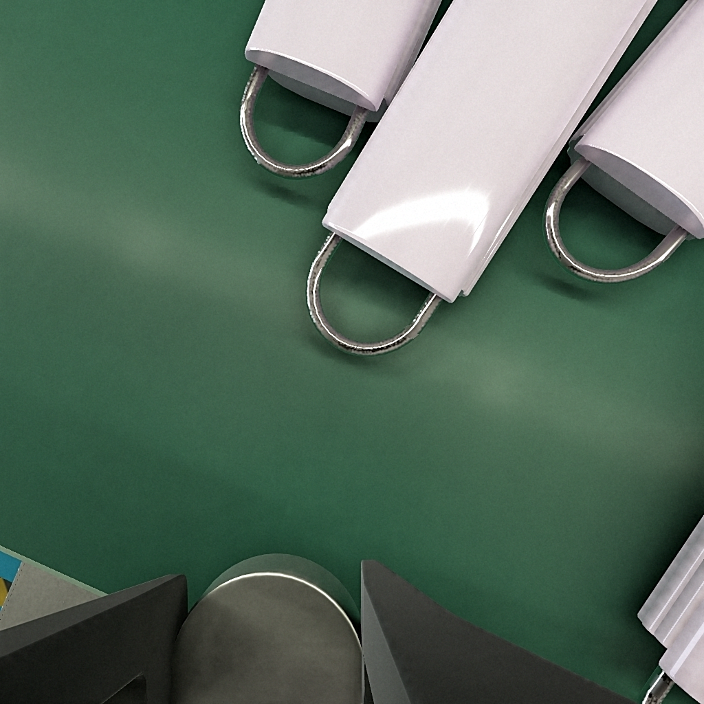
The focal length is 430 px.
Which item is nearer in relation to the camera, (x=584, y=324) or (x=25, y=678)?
(x=25, y=678)

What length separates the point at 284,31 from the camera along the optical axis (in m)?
0.098

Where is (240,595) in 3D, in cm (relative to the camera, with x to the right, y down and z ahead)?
(-1.7, 3.8, 6.7)

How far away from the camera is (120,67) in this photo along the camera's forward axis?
12.6 cm

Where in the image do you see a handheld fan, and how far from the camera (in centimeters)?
[403, 207], 9.1 centimeters

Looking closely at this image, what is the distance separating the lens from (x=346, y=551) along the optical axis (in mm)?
108

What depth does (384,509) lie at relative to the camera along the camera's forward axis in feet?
0.359

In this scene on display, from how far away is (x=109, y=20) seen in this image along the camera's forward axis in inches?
5.03

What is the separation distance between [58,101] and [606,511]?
0.617 feet

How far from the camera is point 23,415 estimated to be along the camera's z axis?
11.5cm

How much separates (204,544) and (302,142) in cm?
11.1

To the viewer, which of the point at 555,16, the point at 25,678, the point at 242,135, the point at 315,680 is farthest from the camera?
the point at 242,135

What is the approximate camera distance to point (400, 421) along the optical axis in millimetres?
112

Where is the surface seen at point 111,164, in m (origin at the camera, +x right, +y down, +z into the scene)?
(-0.068, -0.053, 0.122)

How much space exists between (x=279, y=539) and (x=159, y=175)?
0.343 feet

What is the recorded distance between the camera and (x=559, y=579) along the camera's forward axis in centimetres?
10.6

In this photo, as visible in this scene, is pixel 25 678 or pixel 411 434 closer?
pixel 25 678

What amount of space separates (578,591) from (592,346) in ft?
0.201
